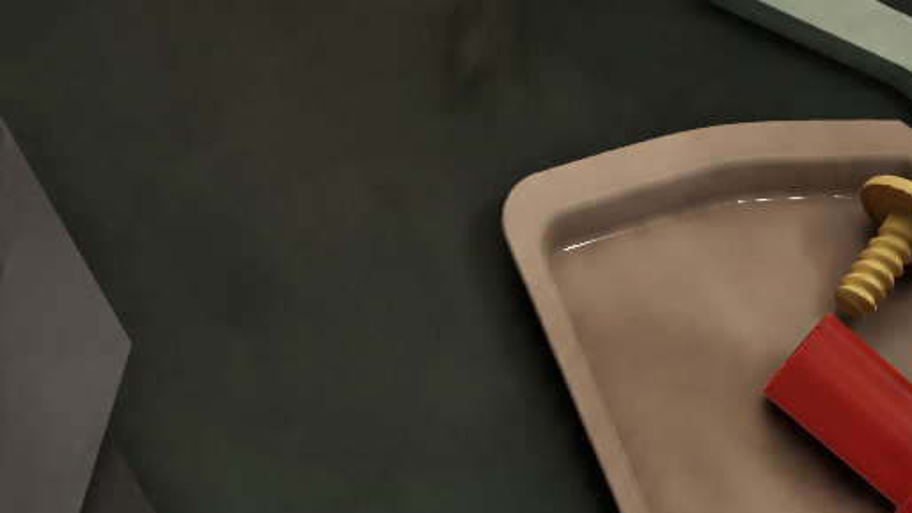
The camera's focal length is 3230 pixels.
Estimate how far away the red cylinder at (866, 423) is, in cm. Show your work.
Real size: about 2.6 cm
Opposite edges: (838, 456), (906, 379)
Size in the image = sqrt((906 - 838)^2 + (456 - 379)^2) = 103 px
Distance = focal length * real size / size in the image = 3230 * 2.6 / 103 = 81.5 cm
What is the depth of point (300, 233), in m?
0.81
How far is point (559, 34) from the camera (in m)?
0.88
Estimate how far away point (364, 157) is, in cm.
83.4
